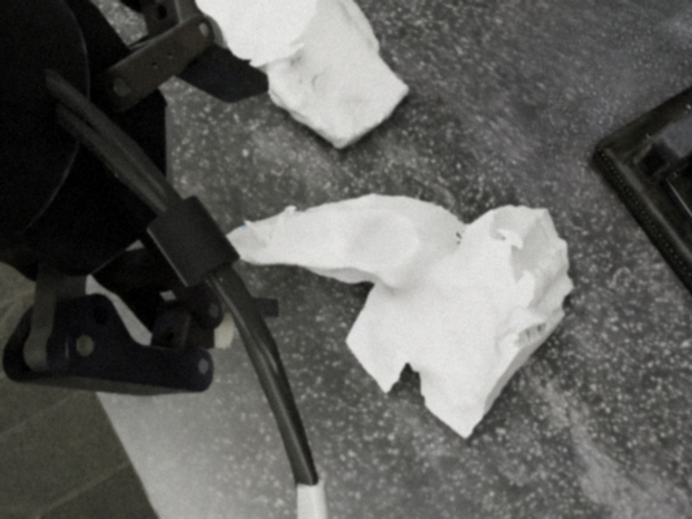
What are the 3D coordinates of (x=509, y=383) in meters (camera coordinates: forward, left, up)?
(0.391, -0.088, -0.067)

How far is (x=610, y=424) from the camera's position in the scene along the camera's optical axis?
39.1cm

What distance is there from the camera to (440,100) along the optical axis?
434 mm

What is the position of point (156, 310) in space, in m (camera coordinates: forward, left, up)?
(0.247, 0.065, -0.018)

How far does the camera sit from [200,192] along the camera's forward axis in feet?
1.320

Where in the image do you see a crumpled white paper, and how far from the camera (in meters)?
(434, 302), 0.362 meters

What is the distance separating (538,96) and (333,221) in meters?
0.179

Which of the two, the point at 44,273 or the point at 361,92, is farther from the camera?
the point at 361,92

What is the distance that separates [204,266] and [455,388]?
0.231m

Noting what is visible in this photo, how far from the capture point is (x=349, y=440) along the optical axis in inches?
14.73

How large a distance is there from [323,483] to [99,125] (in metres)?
0.091

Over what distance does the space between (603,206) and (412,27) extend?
0.158m

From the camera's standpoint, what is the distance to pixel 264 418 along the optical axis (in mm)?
373

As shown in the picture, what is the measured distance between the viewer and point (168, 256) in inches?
6.05

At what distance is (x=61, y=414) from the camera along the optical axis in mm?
1180

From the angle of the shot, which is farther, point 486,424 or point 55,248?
point 486,424

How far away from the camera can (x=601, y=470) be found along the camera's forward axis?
384 mm

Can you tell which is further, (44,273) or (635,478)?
(635,478)
